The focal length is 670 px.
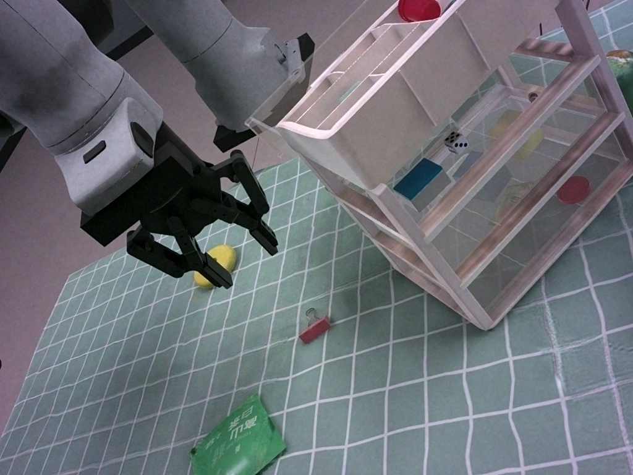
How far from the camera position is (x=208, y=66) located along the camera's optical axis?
3.384ft

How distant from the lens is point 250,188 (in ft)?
1.954

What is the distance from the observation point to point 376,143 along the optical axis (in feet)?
1.549

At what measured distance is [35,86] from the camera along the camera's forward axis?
0.474 m

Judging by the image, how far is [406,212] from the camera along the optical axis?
497 millimetres

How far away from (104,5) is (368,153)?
11.21 inches

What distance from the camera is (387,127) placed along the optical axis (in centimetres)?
47.2

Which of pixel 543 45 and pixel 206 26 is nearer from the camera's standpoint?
pixel 543 45

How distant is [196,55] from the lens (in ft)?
3.348

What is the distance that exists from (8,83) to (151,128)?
0.104 meters

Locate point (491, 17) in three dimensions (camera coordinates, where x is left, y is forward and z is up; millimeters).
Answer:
(-125, 479, 157)

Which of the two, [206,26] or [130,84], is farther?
[206,26]

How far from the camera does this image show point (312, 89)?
0.596 m

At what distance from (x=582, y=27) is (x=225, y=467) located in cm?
50.3

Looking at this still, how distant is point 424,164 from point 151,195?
0.264 meters

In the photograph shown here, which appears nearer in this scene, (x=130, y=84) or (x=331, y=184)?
(x=130, y=84)

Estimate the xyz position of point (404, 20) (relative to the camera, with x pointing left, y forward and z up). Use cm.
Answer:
(-8.0, 61.2, 19.7)
